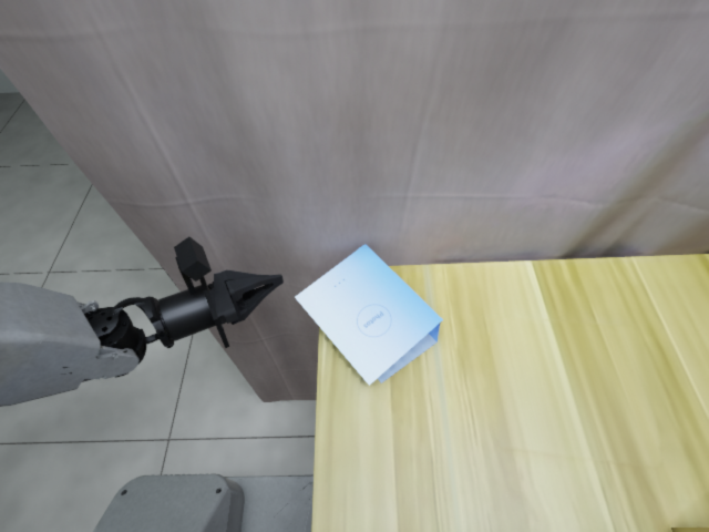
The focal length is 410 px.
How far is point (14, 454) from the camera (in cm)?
116.0
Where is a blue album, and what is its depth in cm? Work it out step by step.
Location: (380, 318)
Opposite edges: (333, 267), (412, 360)
Apparent size = sqrt((412 - 333)**2 + (360 - 267)**2) = 122 px
True size ~ 15.9 cm
Distance from the camera = focal length * true size / apparent size = 410 * 15.9 / 122 = 53.4 cm
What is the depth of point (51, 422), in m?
1.207
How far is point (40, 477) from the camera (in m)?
1.125
